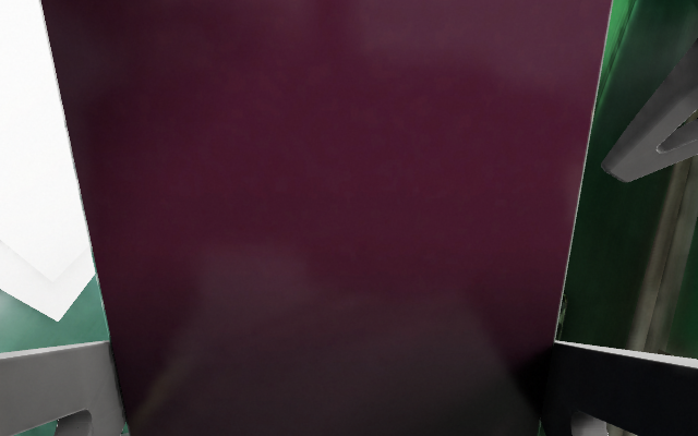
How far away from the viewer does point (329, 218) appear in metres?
0.082

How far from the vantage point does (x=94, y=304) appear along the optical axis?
24.5 centimetres

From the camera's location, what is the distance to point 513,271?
0.281ft

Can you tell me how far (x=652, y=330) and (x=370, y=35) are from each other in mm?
517

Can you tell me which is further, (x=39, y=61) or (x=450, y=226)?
(x=39, y=61)

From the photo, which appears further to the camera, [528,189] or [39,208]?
[39,208]

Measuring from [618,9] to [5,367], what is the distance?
0.632m

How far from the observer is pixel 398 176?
79 millimetres

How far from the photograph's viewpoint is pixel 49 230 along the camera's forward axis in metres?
0.235

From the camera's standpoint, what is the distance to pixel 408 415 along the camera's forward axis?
0.317 ft

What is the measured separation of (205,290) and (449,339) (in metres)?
0.042

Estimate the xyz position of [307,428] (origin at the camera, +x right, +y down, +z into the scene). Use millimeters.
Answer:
(-8, 39, 97)

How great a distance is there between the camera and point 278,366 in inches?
3.62

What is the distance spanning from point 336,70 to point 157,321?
51 mm

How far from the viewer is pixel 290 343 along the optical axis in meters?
0.090

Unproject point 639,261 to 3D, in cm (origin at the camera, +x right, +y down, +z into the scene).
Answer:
(28.7, 4.3, 52.0)

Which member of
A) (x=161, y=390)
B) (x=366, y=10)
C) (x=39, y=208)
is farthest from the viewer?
(x=39, y=208)

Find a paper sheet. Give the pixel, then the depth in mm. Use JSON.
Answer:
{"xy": [53, 295], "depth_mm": 235}
